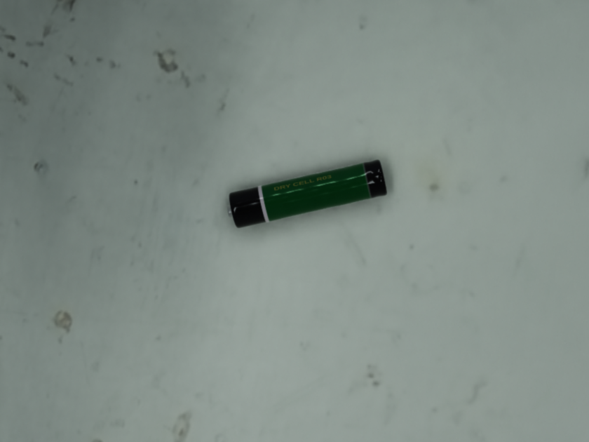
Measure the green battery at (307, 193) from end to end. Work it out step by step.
Physical size ≈ 4.4 cm
Opposite edges: (227, 211), (384, 176)
Size in the image = √((384 - 227)² + (211 - 176)²) = 161 px
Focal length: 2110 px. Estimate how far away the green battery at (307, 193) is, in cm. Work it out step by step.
Depth = focal length × physical size / size in the image = 2110 × 4.4 / 161 = 57.7 cm
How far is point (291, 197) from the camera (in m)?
0.576
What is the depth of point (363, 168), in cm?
57.6
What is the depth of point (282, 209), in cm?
57.7
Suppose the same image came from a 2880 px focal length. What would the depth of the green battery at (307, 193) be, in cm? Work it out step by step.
Depth = focal length × physical size / size in the image = 2880 × 4.4 / 161 = 78.7 cm
